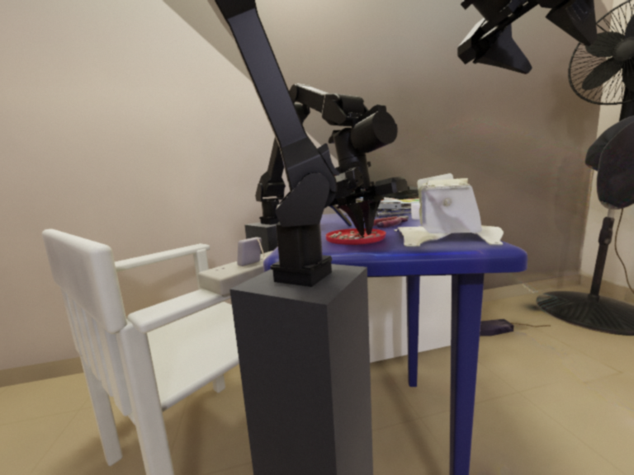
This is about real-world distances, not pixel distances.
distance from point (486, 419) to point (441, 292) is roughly 0.517 m
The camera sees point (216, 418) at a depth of 1.041 m.
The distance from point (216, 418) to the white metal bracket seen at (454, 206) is 1.096 m.
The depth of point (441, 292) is 1.329 m.
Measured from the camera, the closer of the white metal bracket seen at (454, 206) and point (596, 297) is the white metal bracket seen at (454, 206).
